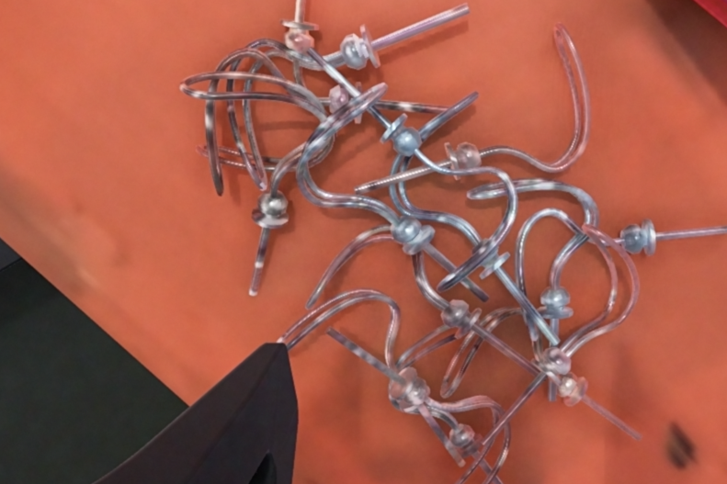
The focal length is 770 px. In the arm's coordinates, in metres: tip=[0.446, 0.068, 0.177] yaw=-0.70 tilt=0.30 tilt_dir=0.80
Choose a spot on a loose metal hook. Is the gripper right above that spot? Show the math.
Loose metal hook: at (349, 48)
Where the gripper would land: (488, 200)
Error right in the image ≈ -0.032 m
Error up in the image ≈ 0.037 m
Image right, in the arm's axes = (cos(yaw), sin(yaw)) = (cos(-0.70), sin(-0.70)) = (0.765, -0.644)
Image up, in the arm's axes = (-sin(yaw), cos(yaw)) = (0.644, 0.765)
Move = error right × image right + error up × image up = -0.032 × (0.765, -0.644) + 0.037 × (0.644, 0.765) = (-0.001, 0.049) m
Target = tip + move = (0.446, 0.068) + (-0.001, 0.049) = (0.445, 0.117) m
Length of the move = √((-0.001)² + 0.049²) = 0.049 m
Lined up (within 0.02 m)? 0.049 ≥ 0.02, so no
